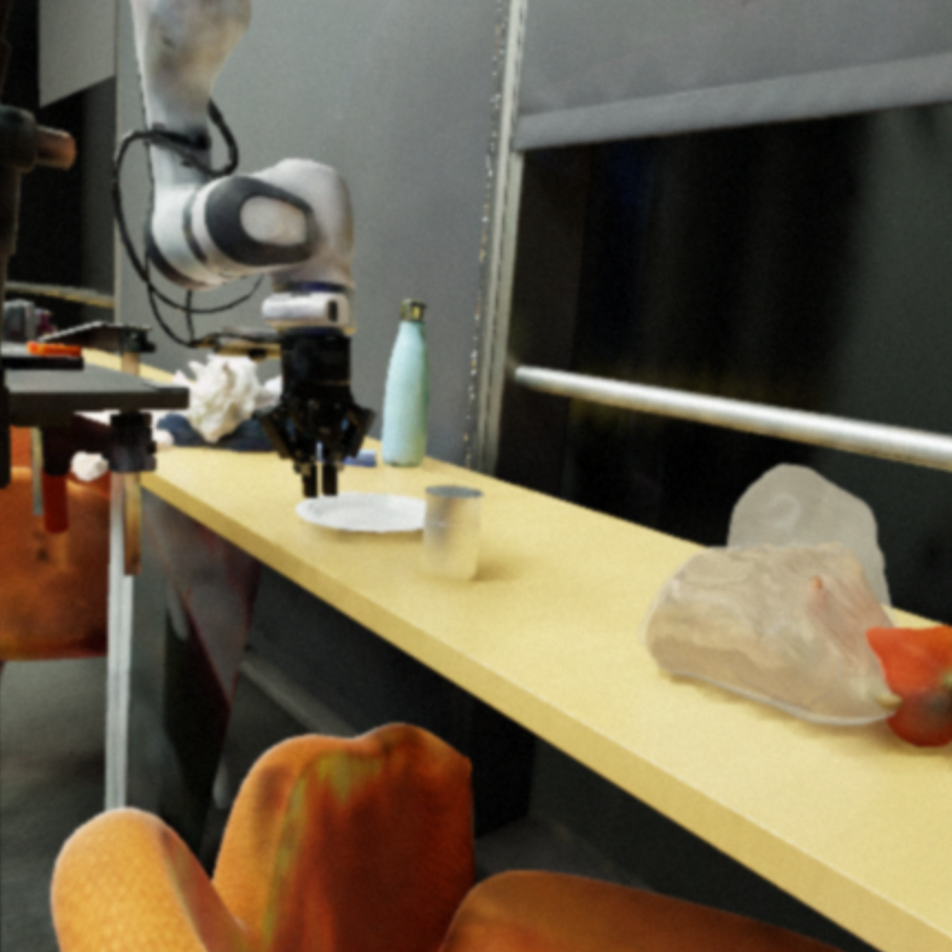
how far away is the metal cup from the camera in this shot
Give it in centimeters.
about 77.7 cm

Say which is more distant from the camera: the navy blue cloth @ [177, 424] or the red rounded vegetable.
the navy blue cloth

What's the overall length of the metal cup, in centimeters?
about 9.9 cm

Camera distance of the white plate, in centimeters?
about 103.5 cm

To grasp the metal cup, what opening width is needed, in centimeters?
about 5.4 cm

